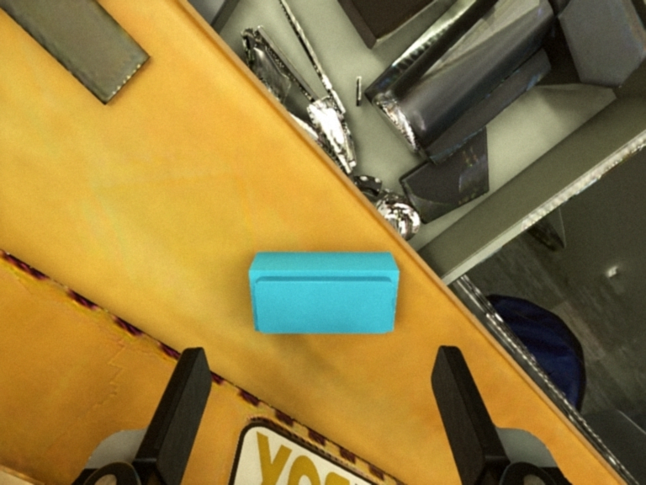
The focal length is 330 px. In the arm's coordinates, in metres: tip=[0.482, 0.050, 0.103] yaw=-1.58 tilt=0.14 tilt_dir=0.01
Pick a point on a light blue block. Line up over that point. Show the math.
Light blue block: at (293, 295)
Spot straight below the gripper: (321, 315)
Gap right in the image ~ -0.011 m
Gap up in the image ~ 0.011 m
Image right, in the arm's axes = (cos(yaw), sin(yaw)) = (cos(-1.58), sin(-1.58)) = (-0.009, -1.000)
Image up, in the arm's axes = (-sin(yaw), cos(yaw)) = (1.000, -0.009)
Move = gap right * image right + gap up * image up = -0.011 * (-0.009, -1.000) + 0.011 * (1.000, -0.009) = (0.011, 0.011) m
New position = tip + move = (0.482, 0.050) + (0.011, 0.011) = (0.493, 0.061) m
Length of the move = sqrt(0.011**2 + 0.011**2) = 0.016 m
Already lined up (within 0.02 m)? 0.016 < 0.02, so yes
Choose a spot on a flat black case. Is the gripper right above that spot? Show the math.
Flat black case: at (344, 6)
Spot straight below the gripper: (321, 315)
Gap right in the image ~ 0.017 m
Gap up in the image ~ 0.147 m
Image right, in the arm's axes = (cos(yaw), sin(yaw)) = (cos(-1.58), sin(-1.58)) = (-0.009, -1.000)
Image up, in the arm's axes = (-sin(yaw), cos(yaw)) = (1.000, -0.009)
Move = gap right * image right + gap up * image up = 0.017 * (-0.009, -1.000) + 0.147 * (1.000, -0.009) = (0.147, -0.018) m
New position = tip + move = (0.482, 0.050) + (0.147, -0.018) = (0.629, 0.032) m
Length of the move = sqrt(0.147**2 + (-0.018)**2) = 0.148 m
Lined up (within 0.02 m)? 0.148 >= 0.02, so no
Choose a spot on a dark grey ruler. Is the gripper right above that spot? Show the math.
Dark grey ruler: at (104, 50)
Spot straight below the gripper: (321, 315)
Gap right in the image ~ -0.080 m
Gap up in the image ~ 0.102 m
Image right, in the arm's axes = (cos(yaw), sin(yaw)) = (cos(-1.58), sin(-1.58)) = (-0.009, -1.000)
Image up, in the arm's axes = (-sin(yaw), cos(yaw)) = (1.000, -0.009)
Move = gap right * image right + gap up * image up = -0.080 * (-0.009, -1.000) + 0.102 * (1.000, -0.009) = (0.103, 0.079) m
New position = tip + move = (0.482, 0.050) + (0.103, 0.079) = (0.585, 0.129) m
Length of the move = sqrt(0.103**2 + 0.079**2) = 0.130 m
Lined up (within 0.02 m)? 0.130 >= 0.02, so no
